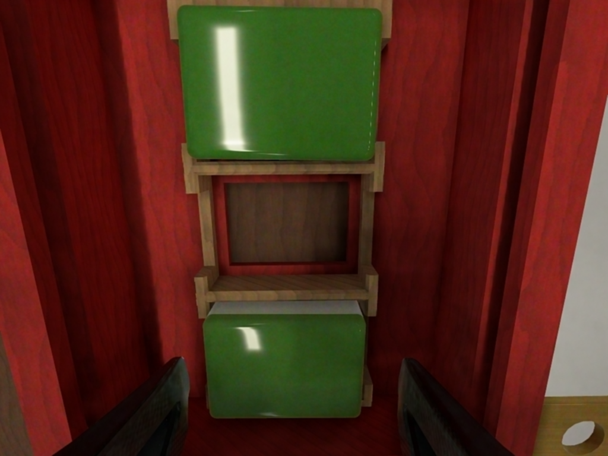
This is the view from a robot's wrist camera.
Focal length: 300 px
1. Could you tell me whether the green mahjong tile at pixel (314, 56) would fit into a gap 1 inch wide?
No
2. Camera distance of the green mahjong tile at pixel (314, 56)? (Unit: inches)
3.0 inches
